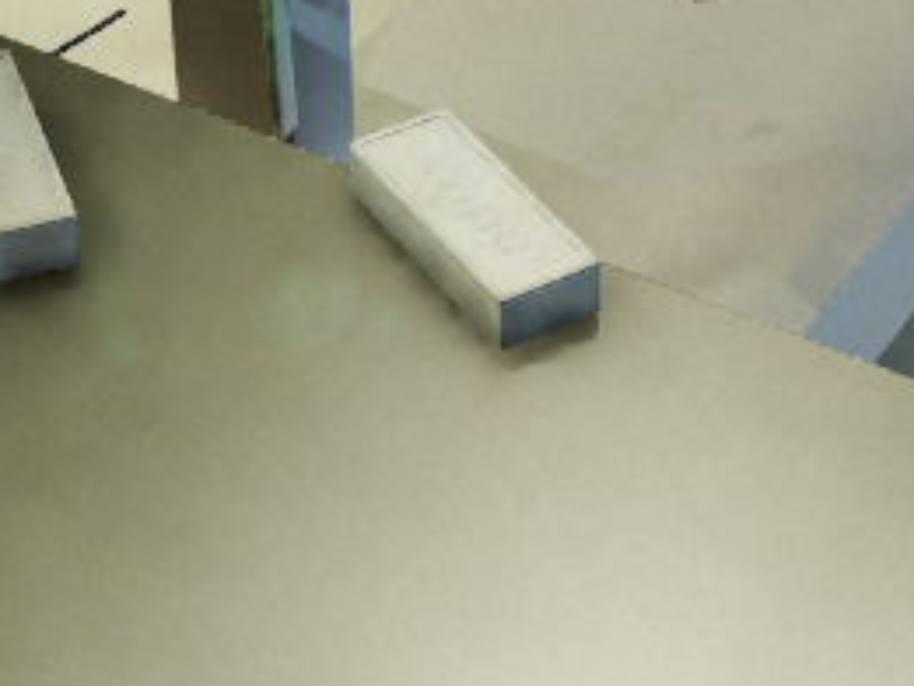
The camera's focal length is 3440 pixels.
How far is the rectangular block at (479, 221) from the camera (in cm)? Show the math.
Actual span ≈ 5.5 cm
Edge pixels: (429, 272), (519, 182)
Span in the image = √((519 − 429)² + (272 − 182)²) = 127 px
Distance from the camera = focal length × actual span ÷ span in the image = 3440 × 5.5 ÷ 127 = 149.0 cm
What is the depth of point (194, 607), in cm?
128.8
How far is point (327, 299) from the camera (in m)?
1.430
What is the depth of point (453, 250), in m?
1.413
